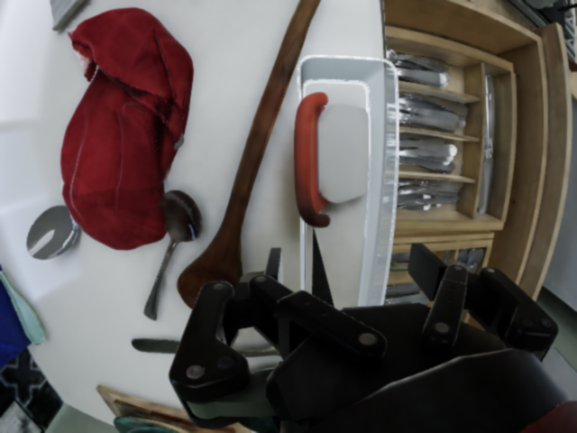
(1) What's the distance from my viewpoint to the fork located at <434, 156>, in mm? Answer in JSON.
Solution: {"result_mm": 367}
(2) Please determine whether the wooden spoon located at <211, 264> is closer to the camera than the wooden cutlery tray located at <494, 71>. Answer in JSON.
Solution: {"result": true}
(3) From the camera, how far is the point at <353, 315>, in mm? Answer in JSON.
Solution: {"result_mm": 89}
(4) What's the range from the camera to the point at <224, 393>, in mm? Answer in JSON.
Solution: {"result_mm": 61}
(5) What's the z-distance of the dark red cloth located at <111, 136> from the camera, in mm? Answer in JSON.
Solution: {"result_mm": 178}
